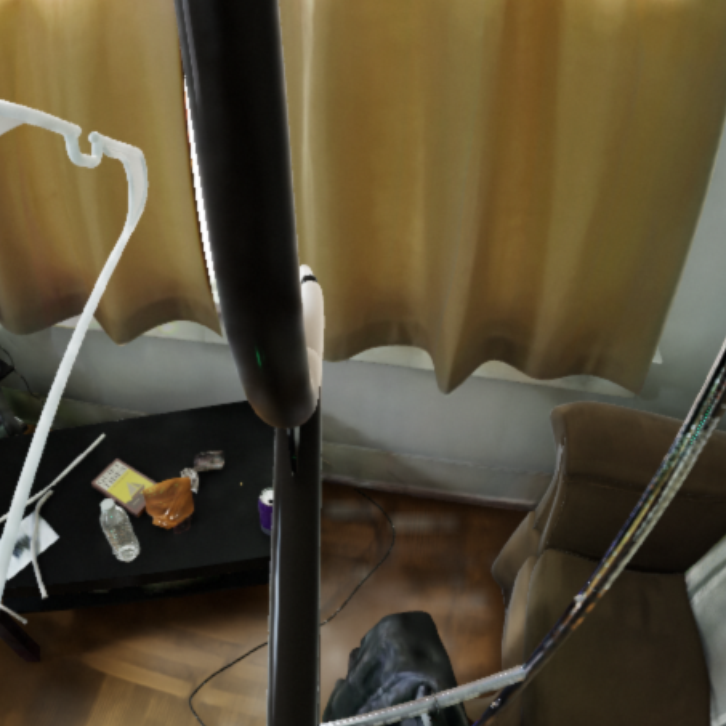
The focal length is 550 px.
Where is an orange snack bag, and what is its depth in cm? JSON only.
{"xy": [162, 500], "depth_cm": 127.3}
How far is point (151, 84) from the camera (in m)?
1.045
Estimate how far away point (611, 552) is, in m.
0.454
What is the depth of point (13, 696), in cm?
132.2
